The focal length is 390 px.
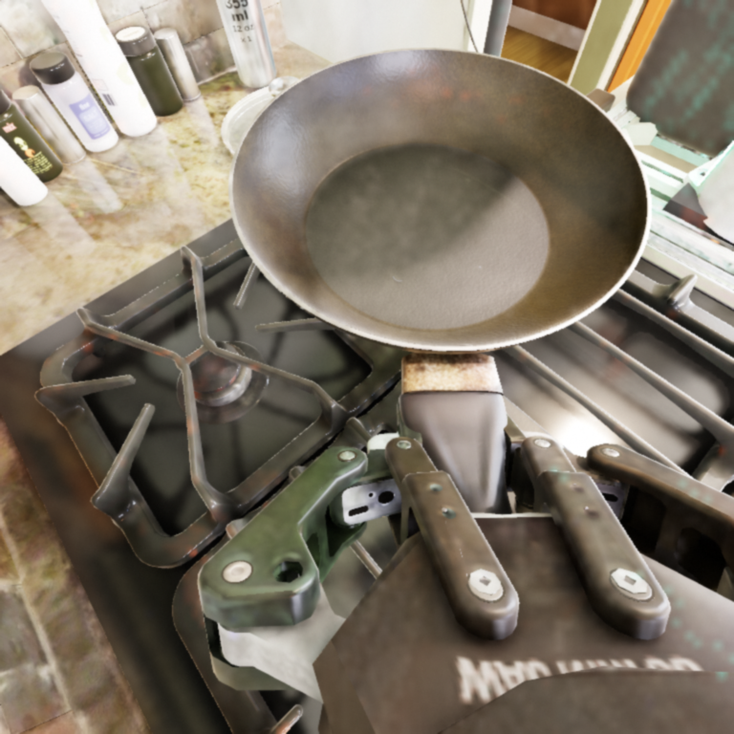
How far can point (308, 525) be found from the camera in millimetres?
94

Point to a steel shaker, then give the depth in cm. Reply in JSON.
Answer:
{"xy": [28, 100], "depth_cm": 45.2}

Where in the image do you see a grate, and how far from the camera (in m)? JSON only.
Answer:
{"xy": [710, 470], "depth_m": 0.270}

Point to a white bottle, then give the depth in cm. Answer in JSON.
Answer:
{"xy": [122, 85], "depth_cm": 48.9}

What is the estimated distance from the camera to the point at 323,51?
2.356 ft

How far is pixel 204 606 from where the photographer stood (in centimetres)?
7.5

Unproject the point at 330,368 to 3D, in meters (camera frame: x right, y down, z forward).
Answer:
(-0.033, 0.001, 0.350)

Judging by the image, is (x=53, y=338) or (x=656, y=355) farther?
(x=53, y=338)

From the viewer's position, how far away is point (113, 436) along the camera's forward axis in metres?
0.328

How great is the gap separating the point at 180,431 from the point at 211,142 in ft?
1.359

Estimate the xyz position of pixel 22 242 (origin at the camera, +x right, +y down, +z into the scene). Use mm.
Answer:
(-404, -146, 453)

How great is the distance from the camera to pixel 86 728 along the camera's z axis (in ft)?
0.797

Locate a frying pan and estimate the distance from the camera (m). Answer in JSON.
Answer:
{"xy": [357, 196], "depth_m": 0.233}

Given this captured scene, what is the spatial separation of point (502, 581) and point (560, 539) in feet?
0.086

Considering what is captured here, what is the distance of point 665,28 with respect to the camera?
1.724ft

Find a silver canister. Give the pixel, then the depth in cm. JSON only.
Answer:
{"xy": [246, 38], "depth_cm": 52.8}

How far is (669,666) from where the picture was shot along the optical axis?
6.1 cm

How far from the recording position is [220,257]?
15.15 inches

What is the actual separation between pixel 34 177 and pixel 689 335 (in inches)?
27.85

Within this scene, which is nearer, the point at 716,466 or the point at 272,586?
the point at 272,586

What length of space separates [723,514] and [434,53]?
0.873 ft

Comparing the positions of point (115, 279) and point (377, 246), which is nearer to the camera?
point (377, 246)
